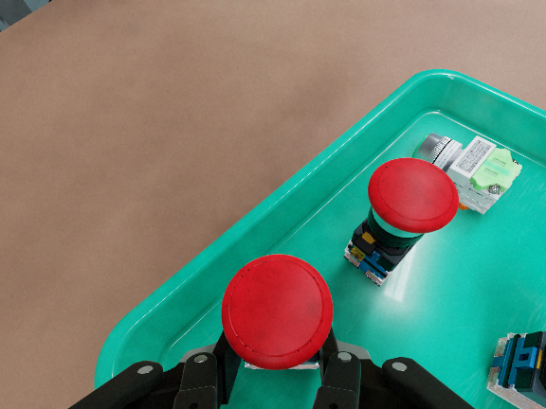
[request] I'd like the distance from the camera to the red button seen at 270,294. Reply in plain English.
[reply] The photo places the red button seen at 270,294 at a depth of 104 mm.
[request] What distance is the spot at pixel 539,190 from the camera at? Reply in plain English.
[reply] The spot at pixel 539,190 lies at roughly 211 mm from the camera.
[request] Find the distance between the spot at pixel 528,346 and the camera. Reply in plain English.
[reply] The distance between the lens and the spot at pixel 528,346 is 137 mm.
